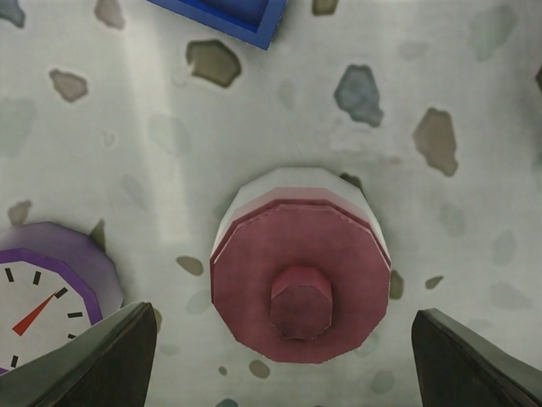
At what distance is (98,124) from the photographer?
0.178m

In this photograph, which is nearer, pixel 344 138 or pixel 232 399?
pixel 344 138

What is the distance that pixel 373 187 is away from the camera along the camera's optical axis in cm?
18.1

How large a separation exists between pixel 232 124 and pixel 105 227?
0.171 ft

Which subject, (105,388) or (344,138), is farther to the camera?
(344,138)

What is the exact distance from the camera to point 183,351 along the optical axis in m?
0.204

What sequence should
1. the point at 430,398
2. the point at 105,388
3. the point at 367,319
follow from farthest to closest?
the point at 367,319
the point at 430,398
the point at 105,388

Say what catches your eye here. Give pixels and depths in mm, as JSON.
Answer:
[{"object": "round lidded container", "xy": [270, 186], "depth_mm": 166}, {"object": "pink lid", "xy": [312, 286], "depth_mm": 147}]

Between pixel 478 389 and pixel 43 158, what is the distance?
13.8 centimetres

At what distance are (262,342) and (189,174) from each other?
5.4 centimetres

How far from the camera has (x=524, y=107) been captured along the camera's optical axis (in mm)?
171

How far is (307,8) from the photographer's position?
16.4 centimetres

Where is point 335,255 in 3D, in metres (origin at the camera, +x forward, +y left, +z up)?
(0.156, -0.017, -0.013)

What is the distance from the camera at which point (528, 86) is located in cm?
16.9

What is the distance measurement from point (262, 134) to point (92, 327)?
0.255 ft

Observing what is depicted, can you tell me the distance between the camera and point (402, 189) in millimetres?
181

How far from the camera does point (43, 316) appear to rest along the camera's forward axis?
0.583 ft

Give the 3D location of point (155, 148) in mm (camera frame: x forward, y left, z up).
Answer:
(179, 34, 16)
